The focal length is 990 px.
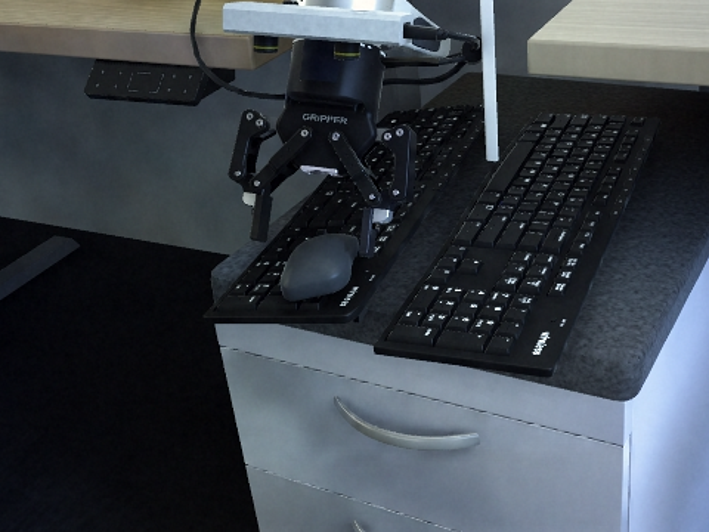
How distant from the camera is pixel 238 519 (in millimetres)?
1406

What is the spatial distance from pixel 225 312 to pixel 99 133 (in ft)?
4.67

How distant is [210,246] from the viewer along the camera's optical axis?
6.978 feet

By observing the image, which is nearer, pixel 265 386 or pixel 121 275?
pixel 265 386

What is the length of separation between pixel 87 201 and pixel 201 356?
2.106 ft

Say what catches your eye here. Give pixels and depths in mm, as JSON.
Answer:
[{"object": "drawer", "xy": [380, 455], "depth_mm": 891}, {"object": "mouse", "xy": [334, 260], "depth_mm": 767}, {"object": "keyboard", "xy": [528, 262], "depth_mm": 794}]

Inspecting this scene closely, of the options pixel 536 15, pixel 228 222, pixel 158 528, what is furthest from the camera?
pixel 228 222

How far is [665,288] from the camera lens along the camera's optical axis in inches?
30.68

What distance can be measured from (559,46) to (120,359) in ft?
4.11

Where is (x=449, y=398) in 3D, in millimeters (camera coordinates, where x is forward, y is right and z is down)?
(813, 78, 109)

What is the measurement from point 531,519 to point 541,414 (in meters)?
0.12

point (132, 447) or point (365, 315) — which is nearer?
point (365, 315)

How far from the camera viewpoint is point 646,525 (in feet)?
2.84

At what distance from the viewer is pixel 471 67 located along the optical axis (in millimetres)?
1630

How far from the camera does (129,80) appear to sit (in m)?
0.92

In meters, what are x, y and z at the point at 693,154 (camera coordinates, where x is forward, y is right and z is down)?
(0.988, 0.341, -0.112)

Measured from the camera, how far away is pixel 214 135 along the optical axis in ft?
6.46

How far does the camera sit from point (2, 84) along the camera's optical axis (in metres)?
2.19
